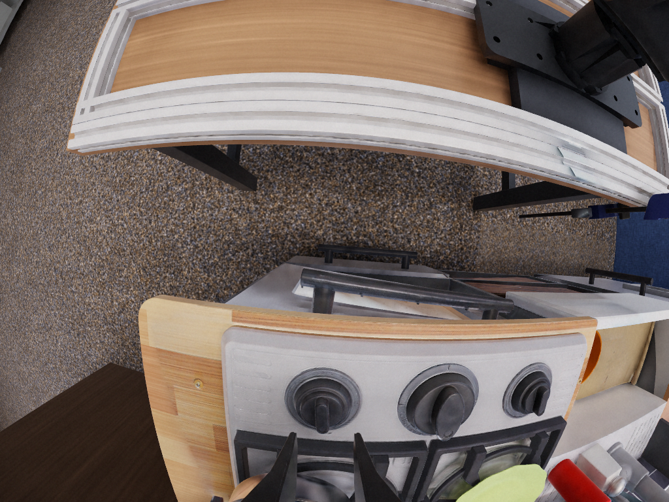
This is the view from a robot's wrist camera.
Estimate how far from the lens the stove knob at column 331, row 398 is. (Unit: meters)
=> Looks like 0.154 m.
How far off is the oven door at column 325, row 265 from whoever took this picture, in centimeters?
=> Estimated at 52.9 cm.
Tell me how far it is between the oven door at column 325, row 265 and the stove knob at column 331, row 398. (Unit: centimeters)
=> It's about 38.0 cm.
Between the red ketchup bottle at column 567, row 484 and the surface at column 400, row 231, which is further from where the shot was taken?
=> The surface at column 400, row 231 lies farther out.
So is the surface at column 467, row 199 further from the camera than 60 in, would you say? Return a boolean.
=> false
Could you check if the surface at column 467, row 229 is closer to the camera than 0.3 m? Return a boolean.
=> false
